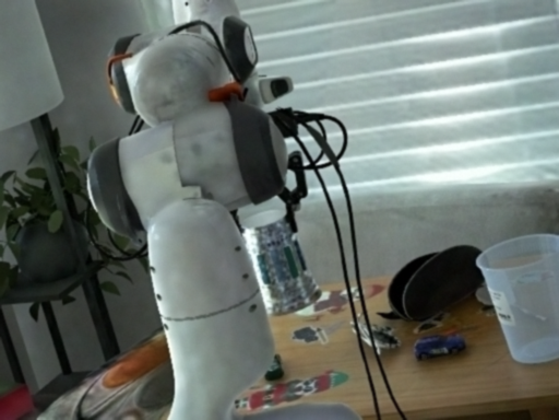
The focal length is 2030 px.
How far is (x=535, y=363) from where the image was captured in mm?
2588

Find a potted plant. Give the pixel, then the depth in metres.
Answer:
(56, 254), 4.465 metres

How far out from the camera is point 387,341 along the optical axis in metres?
2.767

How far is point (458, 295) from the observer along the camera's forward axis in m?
2.855

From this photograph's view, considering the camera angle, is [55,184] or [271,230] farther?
[55,184]

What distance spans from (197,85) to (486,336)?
27.80 inches

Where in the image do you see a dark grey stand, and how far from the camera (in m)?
(87, 277), 4.502 m

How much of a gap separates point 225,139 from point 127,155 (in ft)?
0.354

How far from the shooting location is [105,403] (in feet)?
12.651

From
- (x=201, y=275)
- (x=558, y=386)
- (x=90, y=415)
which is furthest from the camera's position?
(x=90, y=415)

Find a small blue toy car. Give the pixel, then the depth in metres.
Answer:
(443,345), 2.690 metres

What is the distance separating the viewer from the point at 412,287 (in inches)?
110.77

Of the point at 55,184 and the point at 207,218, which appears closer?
the point at 207,218

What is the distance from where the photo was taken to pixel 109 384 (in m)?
3.892

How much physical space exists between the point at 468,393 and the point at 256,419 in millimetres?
462

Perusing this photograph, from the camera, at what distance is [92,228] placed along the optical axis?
14.913 feet

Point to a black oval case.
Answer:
(411, 300)

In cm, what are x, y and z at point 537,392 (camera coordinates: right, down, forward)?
(31.9, 22.4, 250.1)

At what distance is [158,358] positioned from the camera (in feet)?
12.967

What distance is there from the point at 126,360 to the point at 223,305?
74.11 inches

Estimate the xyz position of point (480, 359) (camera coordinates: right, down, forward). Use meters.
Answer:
(0.264, 0.195, 2.651)
